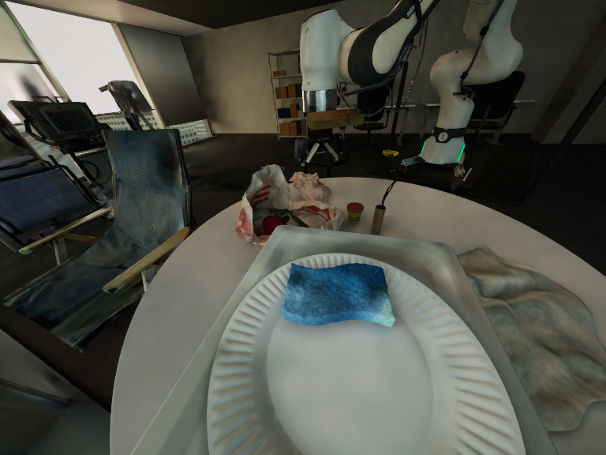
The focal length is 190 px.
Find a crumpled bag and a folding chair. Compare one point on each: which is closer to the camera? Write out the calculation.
Crumpled bag: at (304, 185), depth: about 70.5 cm
Folding chair: at (129, 265), depth: about 104.6 cm
Depths: 70.5 < 104.6
Closer: crumpled bag
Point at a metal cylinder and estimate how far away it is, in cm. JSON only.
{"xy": [378, 221], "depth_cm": 50.1}
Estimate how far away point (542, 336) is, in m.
0.292
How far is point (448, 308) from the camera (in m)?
0.181
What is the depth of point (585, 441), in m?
0.216
